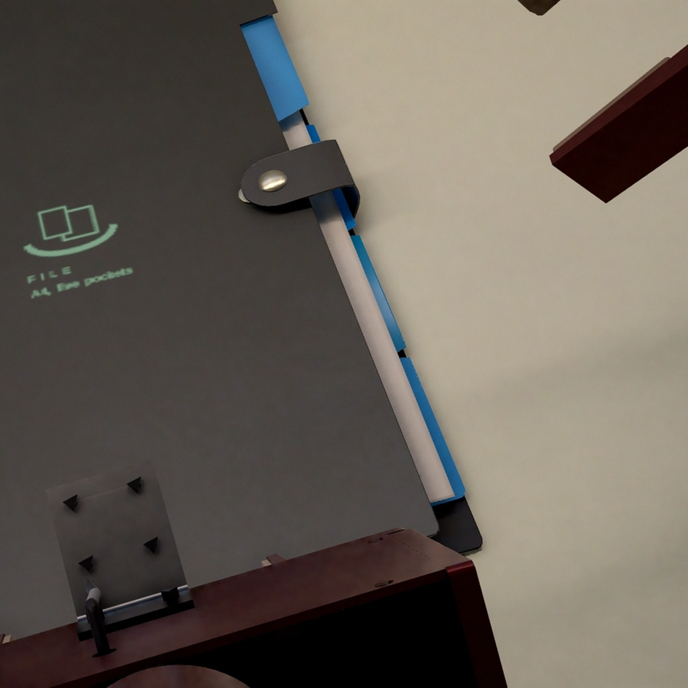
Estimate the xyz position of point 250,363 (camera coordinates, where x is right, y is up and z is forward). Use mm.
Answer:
(-31, -7, 527)

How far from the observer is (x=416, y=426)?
0.52 metres

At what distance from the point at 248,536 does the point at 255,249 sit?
12.4 cm

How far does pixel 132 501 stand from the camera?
38.2cm

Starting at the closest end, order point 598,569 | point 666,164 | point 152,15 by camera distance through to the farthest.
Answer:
1. point 598,569
2. point 666,164
3. point 152,15

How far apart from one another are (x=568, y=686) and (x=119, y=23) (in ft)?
1.14

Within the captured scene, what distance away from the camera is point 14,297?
55.5 centimetres

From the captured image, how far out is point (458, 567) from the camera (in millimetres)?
324

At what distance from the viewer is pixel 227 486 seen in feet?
1.62

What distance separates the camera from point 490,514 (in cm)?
50.0

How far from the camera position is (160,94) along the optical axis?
2.045 feet

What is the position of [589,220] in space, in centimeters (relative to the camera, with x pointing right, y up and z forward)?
(9.2, 4.6, 58.3)

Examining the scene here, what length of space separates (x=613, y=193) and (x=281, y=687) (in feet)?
0.56

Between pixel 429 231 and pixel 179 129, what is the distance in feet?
0.35

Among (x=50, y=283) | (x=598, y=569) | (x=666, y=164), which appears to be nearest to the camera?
(x=598, y=569)

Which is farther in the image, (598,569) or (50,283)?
(50,283)

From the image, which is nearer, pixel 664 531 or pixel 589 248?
pixel 664 531

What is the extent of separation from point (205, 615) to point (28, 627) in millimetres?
139

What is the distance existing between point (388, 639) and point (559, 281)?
0.871 feet

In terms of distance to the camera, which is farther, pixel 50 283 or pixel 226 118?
pixel 226 118

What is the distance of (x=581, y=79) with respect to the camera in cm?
63.6

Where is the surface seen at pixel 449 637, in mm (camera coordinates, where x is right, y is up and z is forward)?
(22, -61, 323)

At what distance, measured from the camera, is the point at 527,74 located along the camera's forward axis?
640mm
